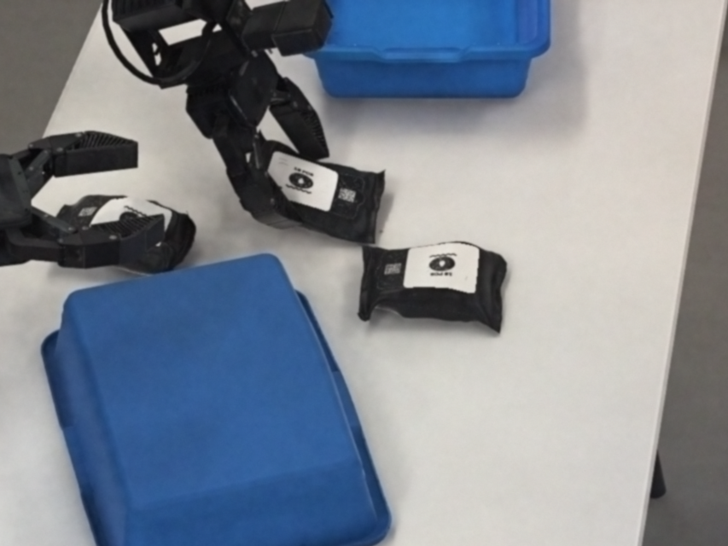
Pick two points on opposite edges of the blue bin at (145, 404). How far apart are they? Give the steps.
True span: about 24.4 cm
Opposite edges: (70, 456), (348, 387)
Apparent span = sqrt((348 - 70)^2 + (456 - 387)^2) = 286 px
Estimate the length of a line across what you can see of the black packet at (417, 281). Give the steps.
True span: about 12.3 cm
Opposite edges: (361, 276), (500, 289)
Apparent span = sqrt((500 - 361)^2 + (289 - 276)^2) = 140 px
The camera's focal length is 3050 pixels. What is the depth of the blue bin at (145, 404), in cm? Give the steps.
Distance = focal length * true span / apparent span = 3050 * 24.4 / 286 = 260.2 cm
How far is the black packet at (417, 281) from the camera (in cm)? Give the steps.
Distance = focal length * true span / apparent span = 3050 * 12.3 / 140 = 268.0 cm
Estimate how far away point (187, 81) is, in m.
2.683
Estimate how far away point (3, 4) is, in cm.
428.0
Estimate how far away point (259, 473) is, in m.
2.437
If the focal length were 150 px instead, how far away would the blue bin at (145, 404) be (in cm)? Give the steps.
Distance = focal length * true span / apparent span = 150 * 24.4 / 286 = 12.8 cm
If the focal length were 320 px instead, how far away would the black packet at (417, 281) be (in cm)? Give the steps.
Distance = focal length * true span / apparent span = 320 * 12.3 / 140 = 28.1 cm
